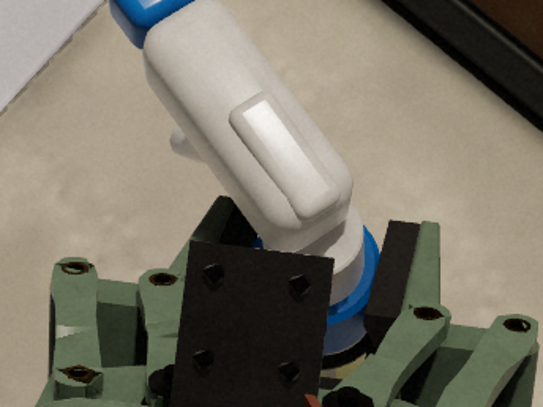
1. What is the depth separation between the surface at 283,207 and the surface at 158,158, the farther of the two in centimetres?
around 27.5 centimeters
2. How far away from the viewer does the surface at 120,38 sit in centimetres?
around 76.0 centimeters
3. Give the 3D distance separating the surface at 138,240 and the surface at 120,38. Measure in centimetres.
around 8.0 centimeters
